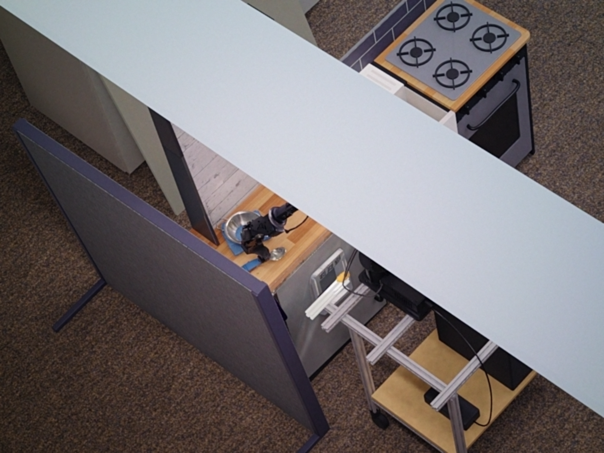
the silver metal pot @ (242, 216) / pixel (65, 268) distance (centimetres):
87
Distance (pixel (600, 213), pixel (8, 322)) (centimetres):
168
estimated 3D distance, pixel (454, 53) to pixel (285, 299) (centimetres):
80
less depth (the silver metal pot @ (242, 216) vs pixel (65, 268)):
silver metal pot @ (242, 216)
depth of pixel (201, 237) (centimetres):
426
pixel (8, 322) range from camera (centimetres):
485
